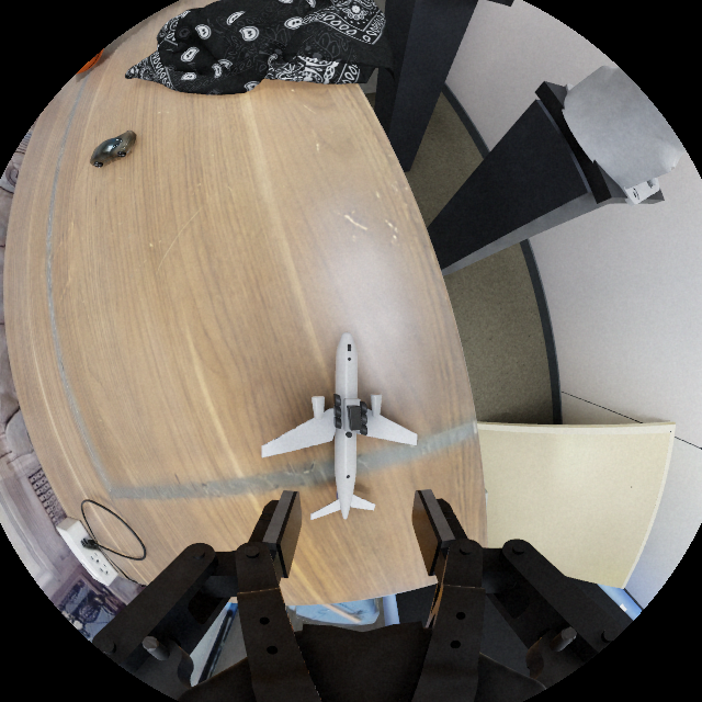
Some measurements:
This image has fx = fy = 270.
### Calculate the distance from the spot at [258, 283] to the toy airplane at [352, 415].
~12.4 cm

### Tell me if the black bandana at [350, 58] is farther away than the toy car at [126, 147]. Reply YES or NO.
NO

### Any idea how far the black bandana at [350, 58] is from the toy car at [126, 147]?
~26.5 cm

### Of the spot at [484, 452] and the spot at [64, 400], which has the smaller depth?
the spot at [64, 400]

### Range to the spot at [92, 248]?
~19.4 cm

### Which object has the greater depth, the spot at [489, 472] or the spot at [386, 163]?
the spot at [489, 472]

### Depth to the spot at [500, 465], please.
~98.9 cm

